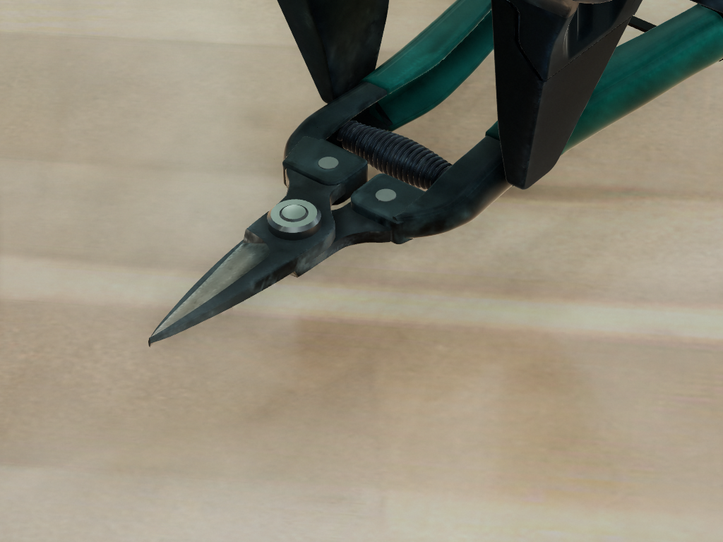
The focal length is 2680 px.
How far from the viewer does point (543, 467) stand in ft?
1.56

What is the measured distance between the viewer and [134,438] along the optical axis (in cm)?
48.6

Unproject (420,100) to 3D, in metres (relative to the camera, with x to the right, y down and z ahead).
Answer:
(0.012, -0.034, 0.537)

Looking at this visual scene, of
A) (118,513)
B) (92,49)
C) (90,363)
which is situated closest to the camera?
(118,513)

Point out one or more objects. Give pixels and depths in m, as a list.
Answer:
- pruning shears (320, 157): 0.511 m

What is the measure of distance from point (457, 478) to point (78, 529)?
0.07m

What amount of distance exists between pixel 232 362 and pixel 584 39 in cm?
9.0

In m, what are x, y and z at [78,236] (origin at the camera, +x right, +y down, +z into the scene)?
(-0.057, -0.007, 0.535)

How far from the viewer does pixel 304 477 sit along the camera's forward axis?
0.48m

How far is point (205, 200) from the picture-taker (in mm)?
544

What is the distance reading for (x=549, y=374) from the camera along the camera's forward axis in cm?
49.7

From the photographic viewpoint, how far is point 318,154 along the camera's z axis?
51.2cm

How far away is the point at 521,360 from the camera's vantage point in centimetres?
50.1

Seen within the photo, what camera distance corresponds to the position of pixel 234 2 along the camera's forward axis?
603 mm

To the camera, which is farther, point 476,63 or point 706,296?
point 476,63

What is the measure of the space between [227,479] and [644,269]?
0.321 feet

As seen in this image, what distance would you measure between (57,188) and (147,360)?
0.06 metres

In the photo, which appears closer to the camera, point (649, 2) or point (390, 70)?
point (390, 70)
